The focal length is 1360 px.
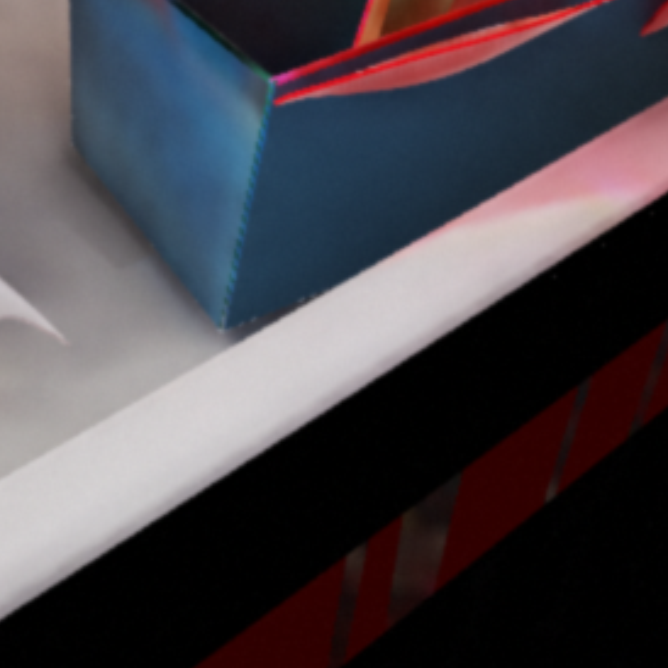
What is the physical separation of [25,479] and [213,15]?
0.145m

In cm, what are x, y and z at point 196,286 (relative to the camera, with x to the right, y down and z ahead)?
(-2.6, -0.9, 26.1)

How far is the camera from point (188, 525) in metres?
0.185

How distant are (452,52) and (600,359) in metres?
0.071

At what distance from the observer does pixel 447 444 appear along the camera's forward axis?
0.233 m

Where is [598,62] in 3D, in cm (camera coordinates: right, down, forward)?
(5.4, -5.5, 27.6)

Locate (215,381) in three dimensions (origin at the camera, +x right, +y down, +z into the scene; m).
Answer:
(-0.017, 0.007, 0.197)

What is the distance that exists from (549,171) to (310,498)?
0.249ft

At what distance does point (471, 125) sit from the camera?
261 millimetres

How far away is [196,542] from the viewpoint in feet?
0.620

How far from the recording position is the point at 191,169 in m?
0.247

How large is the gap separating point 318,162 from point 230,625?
0.079m

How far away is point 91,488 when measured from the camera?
181 millimetres

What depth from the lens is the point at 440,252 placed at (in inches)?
8.76

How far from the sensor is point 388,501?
229mm

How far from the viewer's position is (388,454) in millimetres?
218
